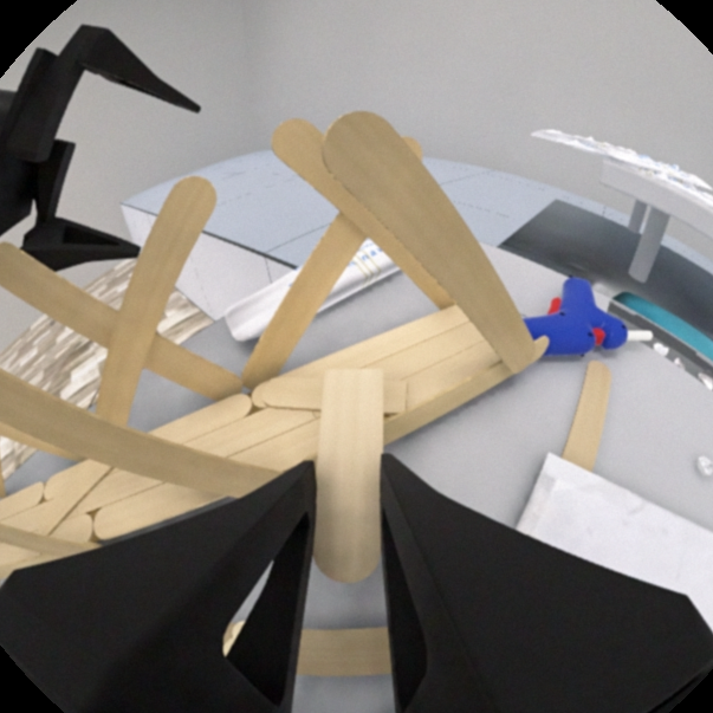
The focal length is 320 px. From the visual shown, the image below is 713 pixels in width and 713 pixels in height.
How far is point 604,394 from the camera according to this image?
15.1 centimetres

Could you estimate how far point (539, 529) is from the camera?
0.103 m

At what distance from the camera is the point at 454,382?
14.4 centimetres

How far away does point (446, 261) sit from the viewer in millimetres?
91

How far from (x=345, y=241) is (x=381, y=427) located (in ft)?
0.289

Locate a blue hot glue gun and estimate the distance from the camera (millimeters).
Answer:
(584, 329), 164 millimeters

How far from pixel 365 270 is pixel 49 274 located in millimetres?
202

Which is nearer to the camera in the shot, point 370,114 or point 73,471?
point 370,114

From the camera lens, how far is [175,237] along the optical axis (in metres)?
0.102

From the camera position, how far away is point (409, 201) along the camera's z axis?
0.245 feet

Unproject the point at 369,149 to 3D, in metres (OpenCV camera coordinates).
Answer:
(0.003, -0.047, 0.063)

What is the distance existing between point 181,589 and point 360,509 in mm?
65

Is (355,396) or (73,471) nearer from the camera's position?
(355,396)

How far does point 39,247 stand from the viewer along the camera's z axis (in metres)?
0.101

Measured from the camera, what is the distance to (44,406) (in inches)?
2.21

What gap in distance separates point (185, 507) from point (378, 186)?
0.135 m

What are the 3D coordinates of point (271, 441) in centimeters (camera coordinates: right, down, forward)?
(-3.7, 3.7, 13.2)

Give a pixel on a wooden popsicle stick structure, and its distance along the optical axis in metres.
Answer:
[436, 238], 0.085 metres
